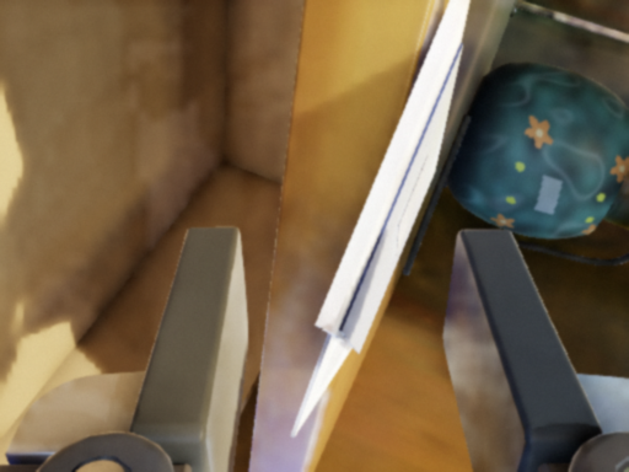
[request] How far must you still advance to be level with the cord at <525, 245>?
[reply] 25.6 cm
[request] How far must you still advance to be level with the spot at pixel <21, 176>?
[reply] 12.3 cm
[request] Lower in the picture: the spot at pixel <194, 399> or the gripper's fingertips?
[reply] the spot at pixel <194, 399>
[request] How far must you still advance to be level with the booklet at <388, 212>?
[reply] 1.0 cm
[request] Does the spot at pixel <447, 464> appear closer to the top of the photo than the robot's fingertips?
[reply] no
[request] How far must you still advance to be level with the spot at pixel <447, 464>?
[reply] 12.7 cm
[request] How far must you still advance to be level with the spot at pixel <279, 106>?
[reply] 26.7 cm
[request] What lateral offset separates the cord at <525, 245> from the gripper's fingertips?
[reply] right: 12.4 cm
